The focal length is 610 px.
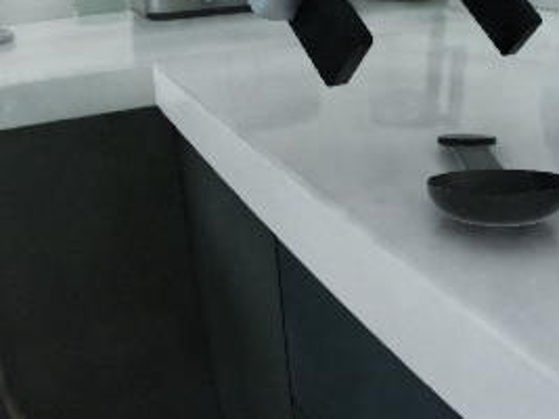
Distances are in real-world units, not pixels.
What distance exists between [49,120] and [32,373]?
0.29 meters

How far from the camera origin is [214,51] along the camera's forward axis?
59.2cm

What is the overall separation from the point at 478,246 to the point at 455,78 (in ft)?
0.86

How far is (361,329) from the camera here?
278mm

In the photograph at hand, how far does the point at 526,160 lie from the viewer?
26.2 centimetres

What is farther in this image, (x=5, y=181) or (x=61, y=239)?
(x=61, y=239)

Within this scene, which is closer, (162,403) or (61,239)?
(61,239)

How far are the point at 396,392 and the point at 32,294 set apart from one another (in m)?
0.46

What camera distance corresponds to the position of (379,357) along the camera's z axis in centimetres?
26.6

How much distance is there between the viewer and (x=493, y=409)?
15.8 cm

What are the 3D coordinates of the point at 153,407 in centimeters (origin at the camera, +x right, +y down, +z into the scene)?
(-15.4, 23.9, 70.4)

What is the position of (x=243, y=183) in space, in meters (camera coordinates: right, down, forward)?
(-0.019, -0.014, 0.333)

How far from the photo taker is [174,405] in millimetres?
714

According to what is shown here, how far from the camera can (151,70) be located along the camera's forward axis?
547 millimetres

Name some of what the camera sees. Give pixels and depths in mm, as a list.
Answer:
- black measuring spoon (543, 200): 177 mm

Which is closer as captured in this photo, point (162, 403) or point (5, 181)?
point (5, 181)

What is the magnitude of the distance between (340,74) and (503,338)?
8.7cm

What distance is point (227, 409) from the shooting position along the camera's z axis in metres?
0.68
